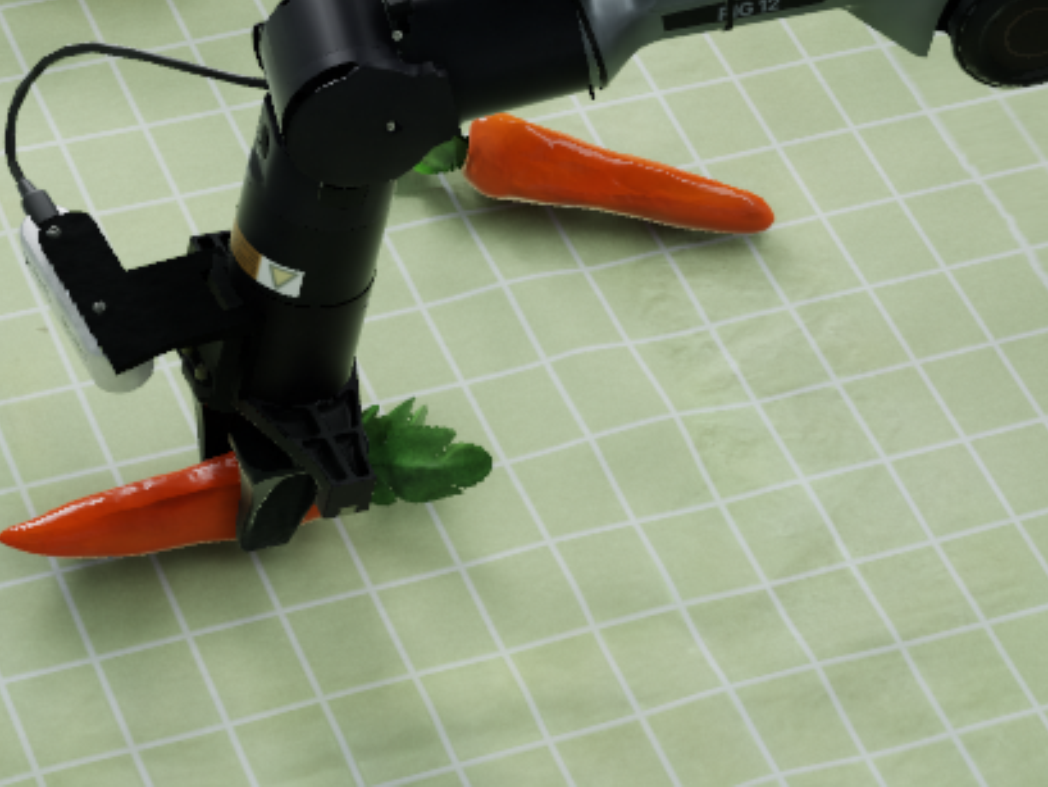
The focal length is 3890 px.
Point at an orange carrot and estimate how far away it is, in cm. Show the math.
Position in the image: (208, 503)
Endpoints: (113, 487), (134, 555)
Apparent size = √((134 − 113)² + (555 − 487)²) = 71 px
Real size ≈ 2.9 cm
Depth = focal length × real size ÷ apparent size = 3890 × 2.9 ÷ 71 = 158.9 cm
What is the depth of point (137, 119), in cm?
176.9
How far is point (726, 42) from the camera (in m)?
1.845
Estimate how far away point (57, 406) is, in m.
1.644
